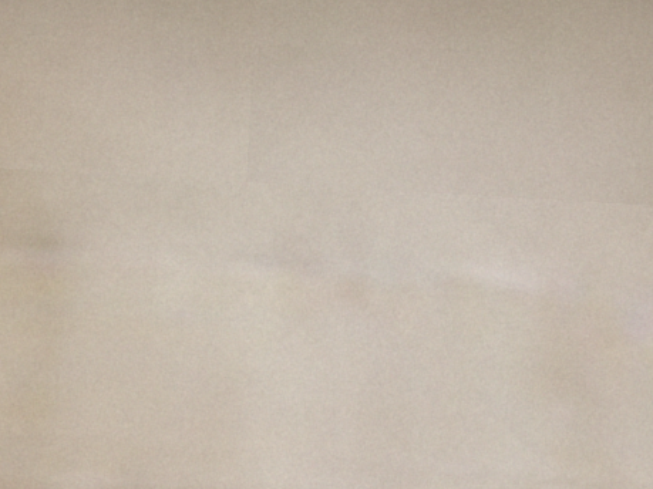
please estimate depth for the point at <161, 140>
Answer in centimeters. 117.4 cm
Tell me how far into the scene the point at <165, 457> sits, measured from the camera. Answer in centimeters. 104.6 cm
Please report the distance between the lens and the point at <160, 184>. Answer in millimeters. 1154 mm
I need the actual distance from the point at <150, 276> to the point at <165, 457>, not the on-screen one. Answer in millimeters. 141 mm
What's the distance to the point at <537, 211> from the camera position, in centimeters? 117.2 cm
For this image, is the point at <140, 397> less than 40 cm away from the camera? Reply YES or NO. NO
